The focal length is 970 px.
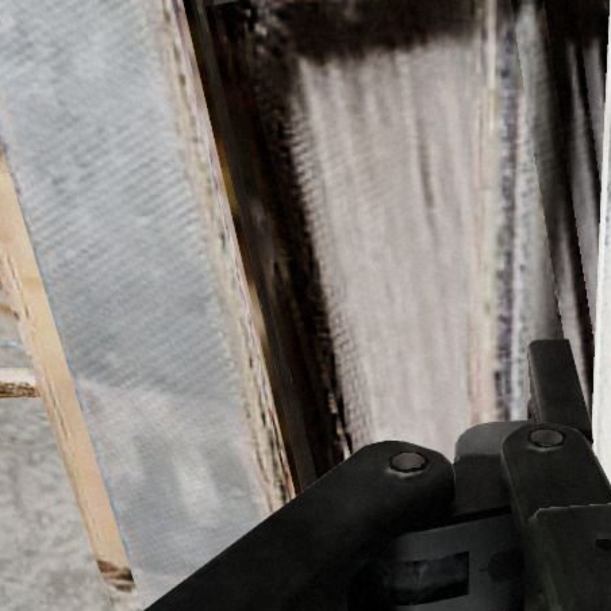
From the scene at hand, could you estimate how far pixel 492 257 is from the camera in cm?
18.1

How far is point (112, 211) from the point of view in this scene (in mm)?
203

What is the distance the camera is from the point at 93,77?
0.640 feet

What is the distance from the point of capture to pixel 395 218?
0.182m

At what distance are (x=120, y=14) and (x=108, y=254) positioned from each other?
4.8 cm

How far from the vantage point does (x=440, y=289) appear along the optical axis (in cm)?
18.5

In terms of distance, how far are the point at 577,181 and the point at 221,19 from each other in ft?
0.238

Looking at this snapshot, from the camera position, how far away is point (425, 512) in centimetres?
11.5

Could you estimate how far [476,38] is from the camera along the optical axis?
16.8cm

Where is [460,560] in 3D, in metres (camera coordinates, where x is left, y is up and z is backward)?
(-0.019, -0.032, -0.119)

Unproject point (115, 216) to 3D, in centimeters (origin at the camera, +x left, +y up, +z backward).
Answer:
(3.8, 1.8, -20.3)

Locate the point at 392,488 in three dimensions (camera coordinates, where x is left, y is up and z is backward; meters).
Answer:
(-0.010, -0.022, -0.115)

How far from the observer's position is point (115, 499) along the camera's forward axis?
0.224 metres

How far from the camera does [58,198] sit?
0.204m

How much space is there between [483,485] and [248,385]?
0.094 meters

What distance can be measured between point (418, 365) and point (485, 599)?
74 mm

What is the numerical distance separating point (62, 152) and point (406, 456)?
0.111 metres
